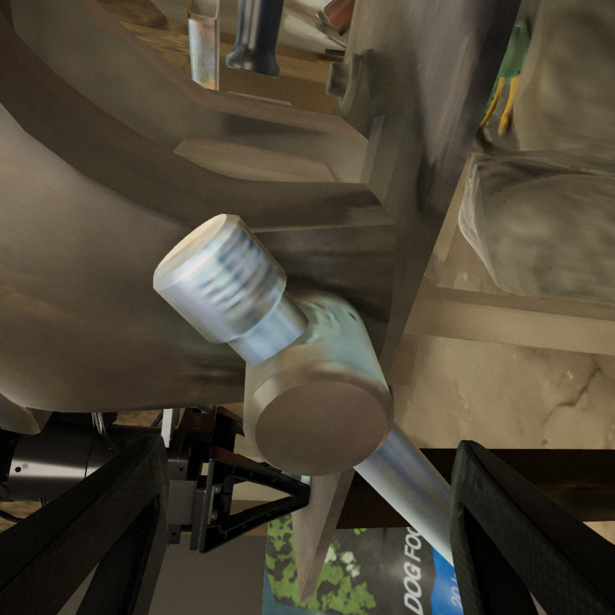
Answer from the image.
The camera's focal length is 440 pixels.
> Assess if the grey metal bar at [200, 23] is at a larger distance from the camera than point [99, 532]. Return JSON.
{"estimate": true}
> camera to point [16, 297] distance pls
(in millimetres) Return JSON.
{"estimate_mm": 131}
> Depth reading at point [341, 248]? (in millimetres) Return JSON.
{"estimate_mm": 135}
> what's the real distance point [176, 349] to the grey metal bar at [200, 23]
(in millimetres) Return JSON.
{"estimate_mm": 260}
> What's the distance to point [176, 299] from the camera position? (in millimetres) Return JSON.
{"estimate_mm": 95}
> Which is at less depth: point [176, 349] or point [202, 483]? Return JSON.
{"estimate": "point [176, 349]"}
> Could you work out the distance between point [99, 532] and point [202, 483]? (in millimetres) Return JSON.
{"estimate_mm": 248}
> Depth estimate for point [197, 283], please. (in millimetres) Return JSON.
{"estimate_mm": 91}
